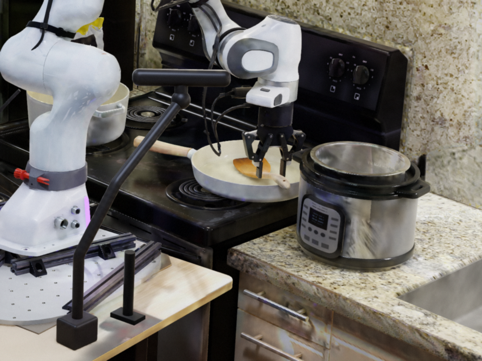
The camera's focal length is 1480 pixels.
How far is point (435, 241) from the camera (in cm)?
324.3
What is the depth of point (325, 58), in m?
3.520
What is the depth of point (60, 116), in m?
2.836
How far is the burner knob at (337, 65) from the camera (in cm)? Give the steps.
Actual size ≈ 4.5 cm
Edge pixels: (337, 58), (337, 77)
Apparent size = 77 - 58 = 19 px
Depth = focal length × actual size / apparent size = 1480 × 4.5 / 19 = 350.5 cm
